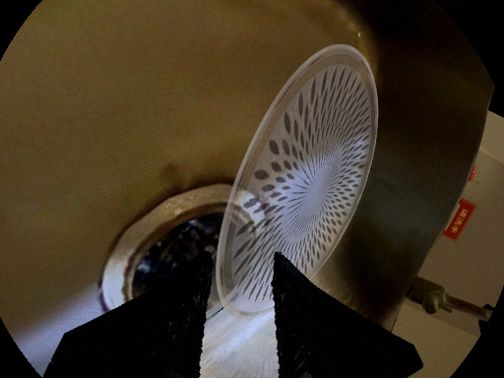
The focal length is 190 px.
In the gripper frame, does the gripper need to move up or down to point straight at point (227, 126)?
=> up
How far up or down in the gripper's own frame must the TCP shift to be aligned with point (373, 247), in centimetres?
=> down 12.3
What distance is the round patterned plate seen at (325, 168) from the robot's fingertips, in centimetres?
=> 11.0
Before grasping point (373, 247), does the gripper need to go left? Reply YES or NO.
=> NO
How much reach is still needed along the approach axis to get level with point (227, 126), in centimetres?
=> 1.1
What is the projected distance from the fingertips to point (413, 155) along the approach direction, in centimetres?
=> 11.8
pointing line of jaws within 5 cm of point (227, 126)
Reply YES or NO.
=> NO
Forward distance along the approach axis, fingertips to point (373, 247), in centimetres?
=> 13.4
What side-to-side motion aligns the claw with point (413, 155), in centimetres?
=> right 21.8
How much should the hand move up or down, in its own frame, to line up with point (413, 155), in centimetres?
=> up 3.7
